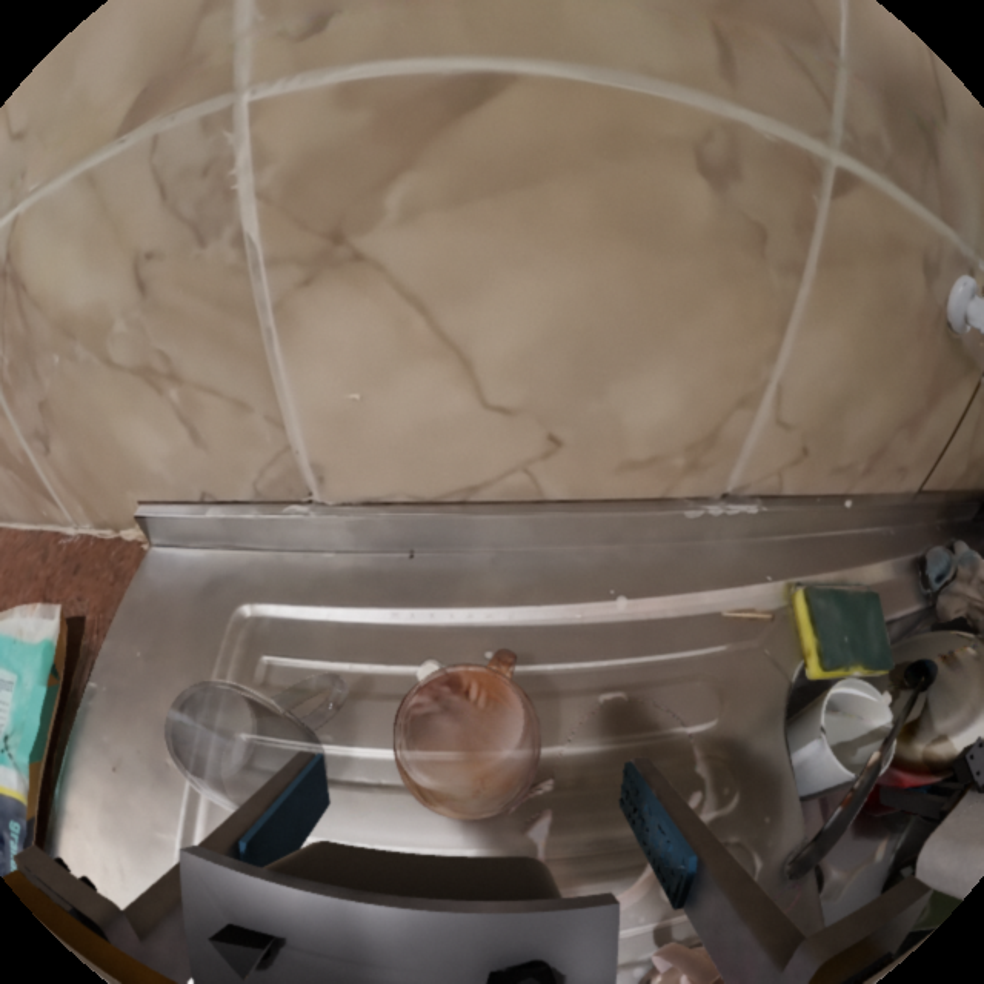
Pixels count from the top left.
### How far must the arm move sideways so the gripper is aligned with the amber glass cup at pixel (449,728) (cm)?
left by 1.3

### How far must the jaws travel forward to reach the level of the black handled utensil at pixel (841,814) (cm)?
6.8

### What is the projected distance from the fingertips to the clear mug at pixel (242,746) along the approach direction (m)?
0.043

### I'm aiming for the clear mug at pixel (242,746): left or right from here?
left

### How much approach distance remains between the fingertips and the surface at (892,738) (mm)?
96

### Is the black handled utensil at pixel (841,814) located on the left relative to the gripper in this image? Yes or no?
no

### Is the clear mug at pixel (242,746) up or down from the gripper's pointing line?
down

